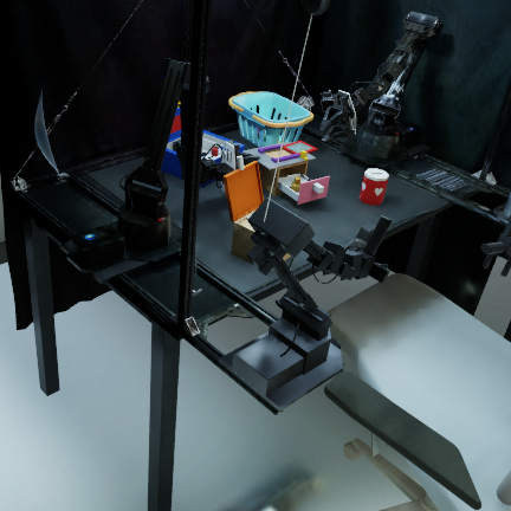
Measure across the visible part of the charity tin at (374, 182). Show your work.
True span ≈ 10.3 cm
Edge pixels: (369, 204), (378, 169)
Span in the image = √((378 − 369)² + (204 − 169)²) = 36 px
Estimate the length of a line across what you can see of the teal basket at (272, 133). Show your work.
True span ≈ 25.1 cm
Edge pixels: (237, 121), (309, 111)
Span in the image = √((309 − 237)² + (121 − 111)²) = 73 px
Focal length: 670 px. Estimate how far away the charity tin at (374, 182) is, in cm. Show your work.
Distance = focal length × true span / span in the image = 670 × 10.3 / 36 = 191.7 cm
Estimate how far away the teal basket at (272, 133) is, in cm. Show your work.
Distance = focal length × true span / span in the image = 670 × 25.1 / 73 = 230.4 cm
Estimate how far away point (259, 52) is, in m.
2.27
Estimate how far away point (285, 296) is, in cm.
130.9
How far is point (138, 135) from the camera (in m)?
2.08
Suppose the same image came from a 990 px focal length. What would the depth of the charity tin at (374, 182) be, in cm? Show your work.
Distance = focal length × true span / span in the image = 990 × 10.3 / 36 = 283.2 cm
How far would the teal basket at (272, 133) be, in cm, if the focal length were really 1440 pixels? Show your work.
Distance = focal length × true span / span in the image = 1440 × 25.1 / 73 = 495.1 cm
